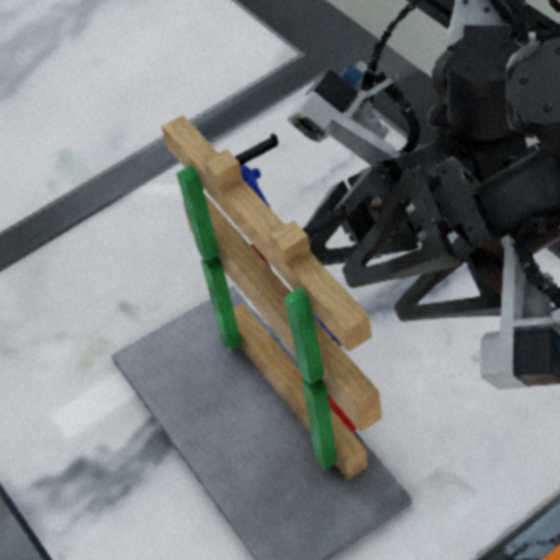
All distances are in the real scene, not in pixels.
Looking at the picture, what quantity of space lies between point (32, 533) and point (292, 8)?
27.09 inches

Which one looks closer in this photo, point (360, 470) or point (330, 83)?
point (330, 83)

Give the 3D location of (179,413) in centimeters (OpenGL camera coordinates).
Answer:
(-8.6, -11.4, -104.0)

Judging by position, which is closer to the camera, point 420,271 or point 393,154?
point 420,271

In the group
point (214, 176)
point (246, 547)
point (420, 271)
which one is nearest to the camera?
point (420, 271)

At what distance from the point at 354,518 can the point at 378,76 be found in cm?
35.0

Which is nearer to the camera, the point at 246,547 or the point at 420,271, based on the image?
the point at 420,271

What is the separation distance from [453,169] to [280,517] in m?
0.355

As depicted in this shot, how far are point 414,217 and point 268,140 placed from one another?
0.180 metres

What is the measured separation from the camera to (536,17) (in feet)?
4.255

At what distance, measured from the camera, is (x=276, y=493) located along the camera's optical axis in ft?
3.212

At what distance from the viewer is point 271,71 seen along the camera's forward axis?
1.323 meters

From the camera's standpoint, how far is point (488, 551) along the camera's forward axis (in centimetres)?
93.5

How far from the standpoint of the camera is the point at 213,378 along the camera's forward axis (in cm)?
105.9

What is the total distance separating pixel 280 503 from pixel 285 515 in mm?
12

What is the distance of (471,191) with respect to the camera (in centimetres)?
74.3

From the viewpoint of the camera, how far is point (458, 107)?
0.896 metres

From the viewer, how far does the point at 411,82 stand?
4.219 ft

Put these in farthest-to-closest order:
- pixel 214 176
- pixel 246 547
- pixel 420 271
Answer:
pixel 246 547 → pixel 214 176 → pixel 420 271

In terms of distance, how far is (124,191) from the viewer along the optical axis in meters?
1.233

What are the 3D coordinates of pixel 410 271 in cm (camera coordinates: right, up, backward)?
(8.1, 0.5, -74.7)

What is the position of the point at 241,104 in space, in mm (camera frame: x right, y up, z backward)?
(-41, 189, -1295)

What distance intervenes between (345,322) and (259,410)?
0.879 ft
